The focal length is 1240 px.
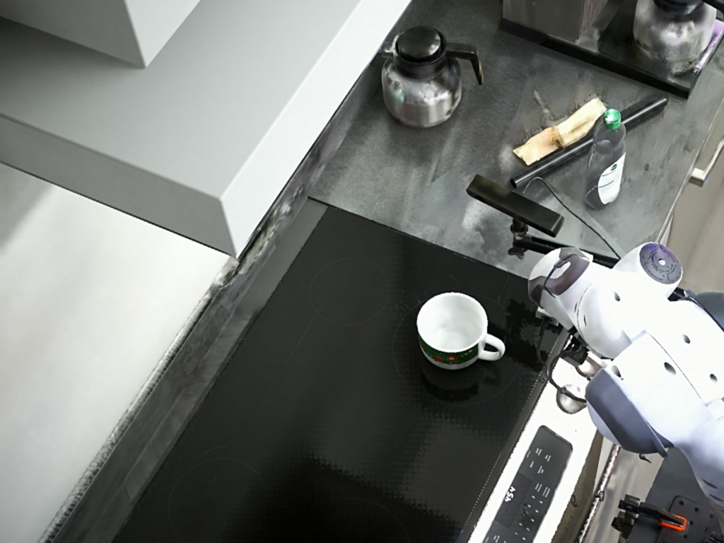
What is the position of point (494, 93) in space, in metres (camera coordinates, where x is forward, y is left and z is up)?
(2.531, -0.270, 0.362)

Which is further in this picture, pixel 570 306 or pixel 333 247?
pixel 333 247

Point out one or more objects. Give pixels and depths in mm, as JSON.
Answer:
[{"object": "dark tube", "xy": [579, 148], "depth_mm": 2413}, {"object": "clear bottle", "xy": [594, 194], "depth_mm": 2304}, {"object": "steel coffee carafe", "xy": [416, 90], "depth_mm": 2409}, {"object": "crumpled tan scrap", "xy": [558, 133], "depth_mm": 2446}]

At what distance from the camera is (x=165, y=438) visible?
2.165 metres

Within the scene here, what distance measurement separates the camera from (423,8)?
2.648m

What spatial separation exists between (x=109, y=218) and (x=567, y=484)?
0.885m

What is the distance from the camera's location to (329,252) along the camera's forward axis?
2349 millimetres

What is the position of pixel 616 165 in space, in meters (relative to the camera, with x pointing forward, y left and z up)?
(2.254, -0.462, 0.191)

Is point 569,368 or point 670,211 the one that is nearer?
point 569,368

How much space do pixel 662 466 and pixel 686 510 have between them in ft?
0.287

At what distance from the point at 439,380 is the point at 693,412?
83.3 cm

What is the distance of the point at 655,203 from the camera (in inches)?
92.54

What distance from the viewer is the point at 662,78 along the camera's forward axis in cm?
248.5

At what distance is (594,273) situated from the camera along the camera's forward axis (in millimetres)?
1598

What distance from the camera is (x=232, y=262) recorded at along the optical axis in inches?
88.06

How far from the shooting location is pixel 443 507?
80.66 inches

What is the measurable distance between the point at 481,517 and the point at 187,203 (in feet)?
3.294

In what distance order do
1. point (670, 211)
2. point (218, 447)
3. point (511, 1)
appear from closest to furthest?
1. point (218, 447)
2. point (670, 211)
3. point (511, 1)
